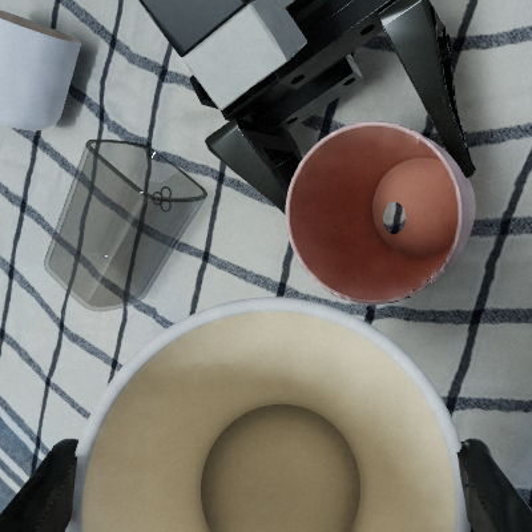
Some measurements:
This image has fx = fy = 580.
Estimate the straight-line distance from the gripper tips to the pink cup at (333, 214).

The Euclidean distance from the gripper fingertips to the pink cup at (333, 214) is 0.186 m.

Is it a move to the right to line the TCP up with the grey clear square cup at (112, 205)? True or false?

false

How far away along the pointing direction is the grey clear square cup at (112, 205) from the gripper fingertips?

Projected onto the approach axis, the distance from the fingertips to the grey clear square cup at (112, 205) comes to 0.211 m.

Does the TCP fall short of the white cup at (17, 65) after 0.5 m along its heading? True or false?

false

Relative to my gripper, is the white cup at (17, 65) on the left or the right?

In the photo, the white cup at (17, 65) is found to the left of the gripper.

